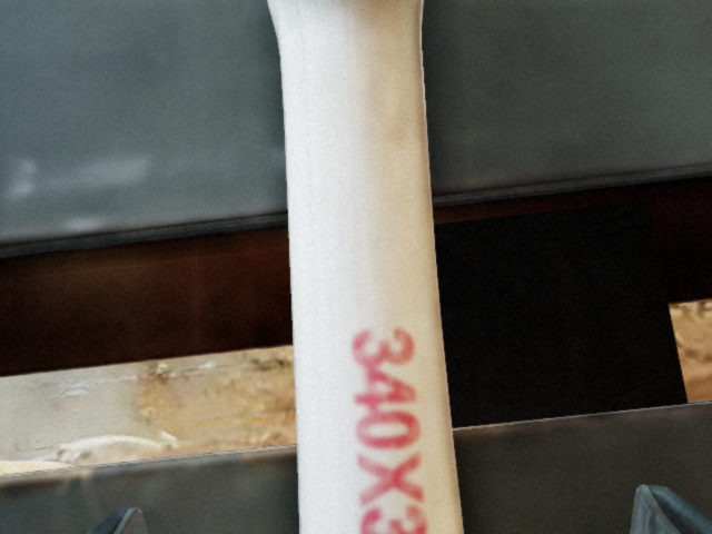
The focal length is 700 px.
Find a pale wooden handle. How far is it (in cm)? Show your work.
Position in the image: (336, 187)
Edges: (290, 271), (436, 262)
Size in pixels = √((436 − 290)² + (271 − 262)²) = 146 px
Actual size ≈ 3.1 cm
Depth = focal length × actual size ÷ size in pixels = 700 × 3.1 ÷ 146 = 14.9 cm
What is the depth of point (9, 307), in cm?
41.0
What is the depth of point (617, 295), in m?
0.382
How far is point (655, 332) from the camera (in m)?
0.377
